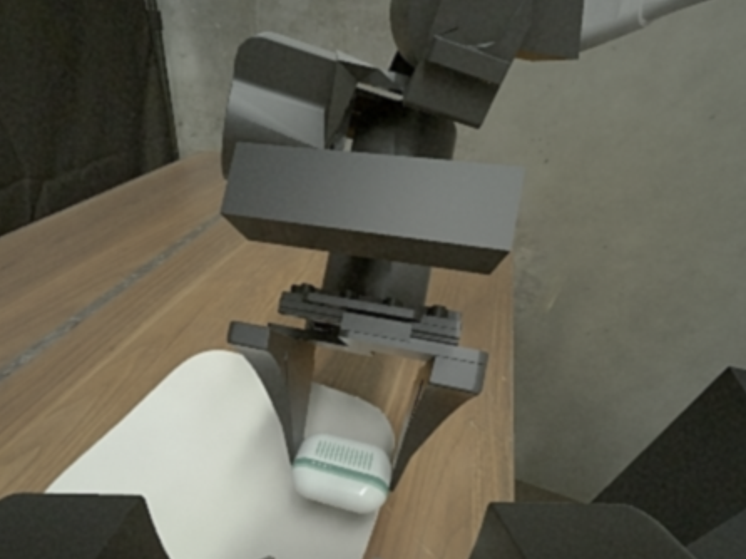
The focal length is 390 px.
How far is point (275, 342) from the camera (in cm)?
17.9
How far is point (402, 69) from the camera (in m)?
0.215
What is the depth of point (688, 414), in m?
0.466
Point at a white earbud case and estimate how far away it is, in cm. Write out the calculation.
Position in the image: (353, 476)
Edges: (295, 458), (389, 485)
Size in the image = sqrt((389 - 295)^2 + (485 - 458)^2) = 98 px
Actual size ≈ 5.9 cm
Depth = focal length * actual size / size in the image = 390 * 5.9 / 98 = 23.5 cm
